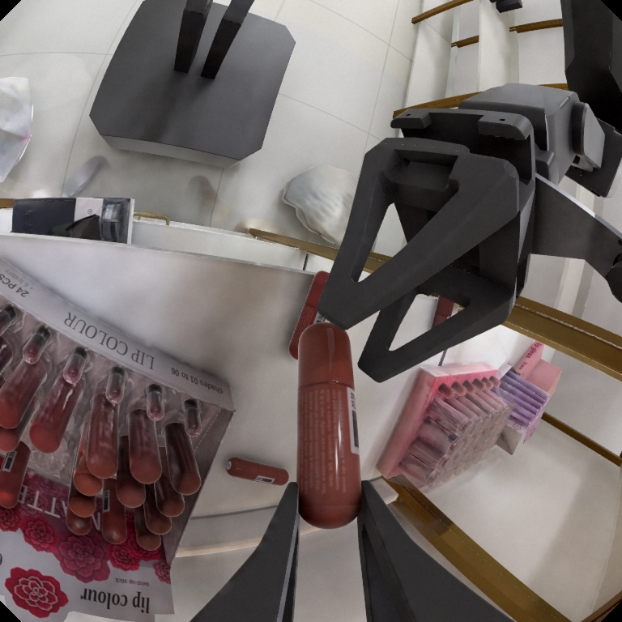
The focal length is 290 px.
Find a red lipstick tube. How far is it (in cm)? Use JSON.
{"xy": [317, 451], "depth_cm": 8.5}
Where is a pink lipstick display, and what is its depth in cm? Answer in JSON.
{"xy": [479, 395], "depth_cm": 35.9}
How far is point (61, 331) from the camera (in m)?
0.135
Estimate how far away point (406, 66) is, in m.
1.241
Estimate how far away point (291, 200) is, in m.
1.108
